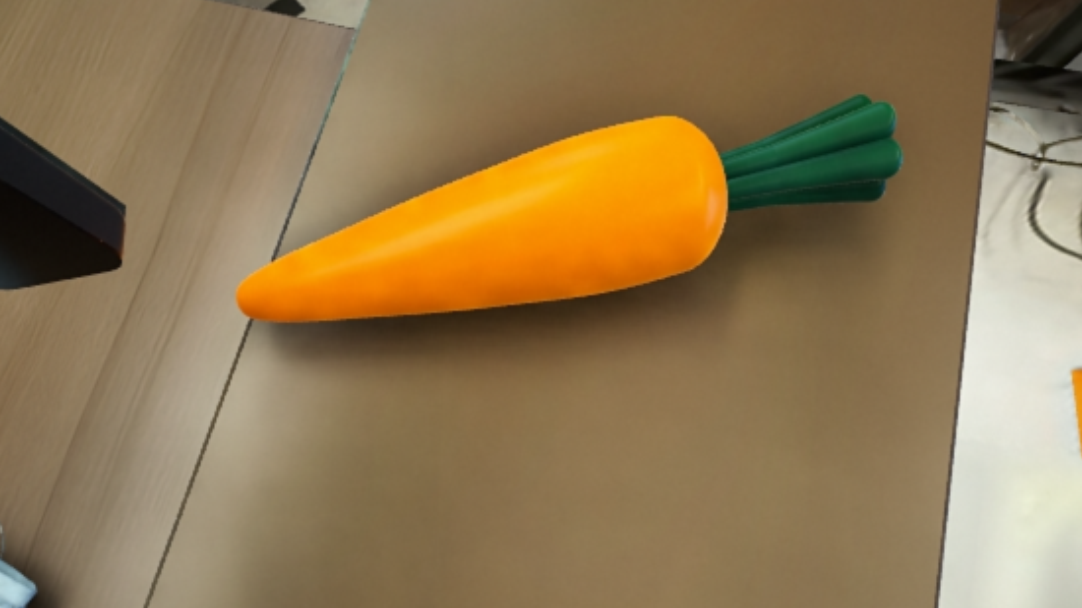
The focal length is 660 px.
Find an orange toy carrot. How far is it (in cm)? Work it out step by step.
Position in the image: (453, 246)
Opposite edges: (236, 302), (892, 138)
Apparent span = sqrt((892 - 236)**2 + (302 - 138)**2) = 676 px
Physical span ~ 12.5 cm
Distance from the camera = focal length * physical span / apparent span = 660 * 12.5 / 676 = 12.2 cm
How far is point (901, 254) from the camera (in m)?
0.144
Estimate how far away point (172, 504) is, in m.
0.263
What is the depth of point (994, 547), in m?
0.919
